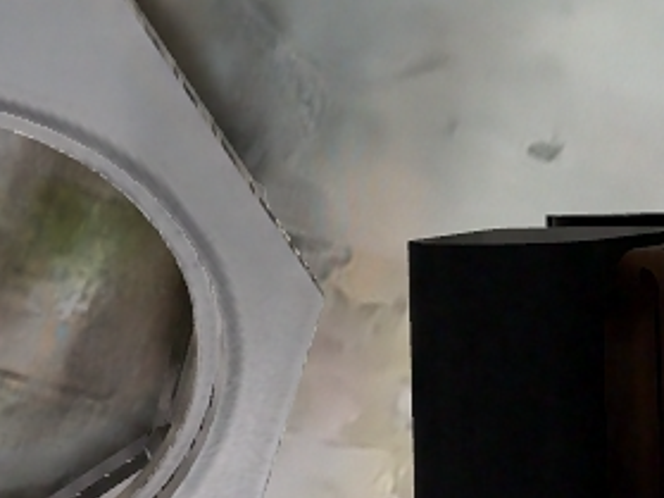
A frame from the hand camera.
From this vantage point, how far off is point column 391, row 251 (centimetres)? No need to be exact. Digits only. 15
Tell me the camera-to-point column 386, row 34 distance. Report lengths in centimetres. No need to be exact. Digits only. 13
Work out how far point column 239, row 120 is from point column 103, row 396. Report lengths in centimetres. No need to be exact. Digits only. 5
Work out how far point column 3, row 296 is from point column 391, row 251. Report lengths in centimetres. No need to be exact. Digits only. 6
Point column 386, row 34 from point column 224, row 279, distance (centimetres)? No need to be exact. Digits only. 5
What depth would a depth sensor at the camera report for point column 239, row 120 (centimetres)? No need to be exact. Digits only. 13
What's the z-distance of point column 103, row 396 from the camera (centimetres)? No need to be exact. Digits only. 14
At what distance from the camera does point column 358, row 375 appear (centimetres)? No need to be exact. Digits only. 16
